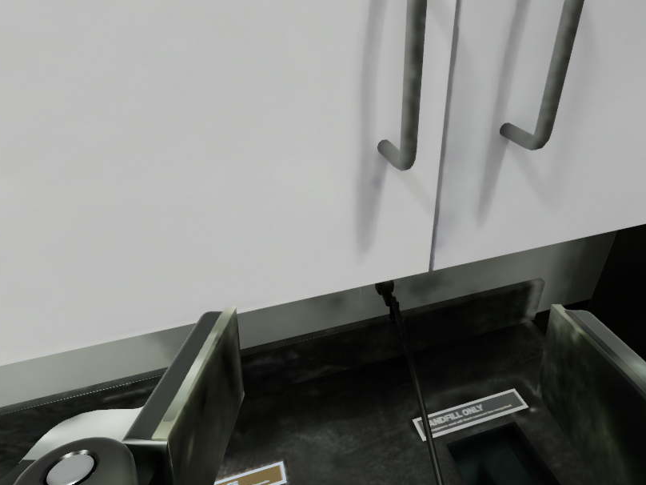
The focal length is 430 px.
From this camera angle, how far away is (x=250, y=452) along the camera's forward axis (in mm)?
680

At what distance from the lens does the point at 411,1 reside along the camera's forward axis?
0.164m

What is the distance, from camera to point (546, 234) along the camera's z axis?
298 mm

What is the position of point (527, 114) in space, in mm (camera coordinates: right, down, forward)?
(118, -73, 242)

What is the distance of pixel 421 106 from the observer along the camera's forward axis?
223 mm

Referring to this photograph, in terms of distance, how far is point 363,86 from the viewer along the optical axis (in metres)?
0.210

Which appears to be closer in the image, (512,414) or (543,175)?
(543,175)

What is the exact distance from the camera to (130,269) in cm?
23.0

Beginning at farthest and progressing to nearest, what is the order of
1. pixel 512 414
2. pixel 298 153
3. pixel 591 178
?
pixel 512 414 > pixel 591 178 > pixel 298 153

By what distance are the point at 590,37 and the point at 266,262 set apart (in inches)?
8.51

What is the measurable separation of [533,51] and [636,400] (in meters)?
0.214

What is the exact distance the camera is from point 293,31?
18.9 cm

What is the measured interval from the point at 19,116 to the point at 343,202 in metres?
0.149

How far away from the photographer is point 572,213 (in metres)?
0.294

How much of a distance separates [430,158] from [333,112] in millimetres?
64

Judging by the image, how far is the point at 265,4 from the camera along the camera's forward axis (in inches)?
7.15

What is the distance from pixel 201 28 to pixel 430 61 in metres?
0.108

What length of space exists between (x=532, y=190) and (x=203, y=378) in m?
0.262

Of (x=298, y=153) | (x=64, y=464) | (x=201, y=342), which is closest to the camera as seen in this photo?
(x=64, y=464)

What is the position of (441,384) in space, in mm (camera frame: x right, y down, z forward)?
(213, 253, 760)

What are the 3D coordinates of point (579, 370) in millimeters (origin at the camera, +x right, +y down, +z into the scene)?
(47, 23, 76)

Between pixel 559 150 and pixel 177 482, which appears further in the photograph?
pixel 559 150

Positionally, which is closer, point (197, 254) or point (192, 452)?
point (192, 452)
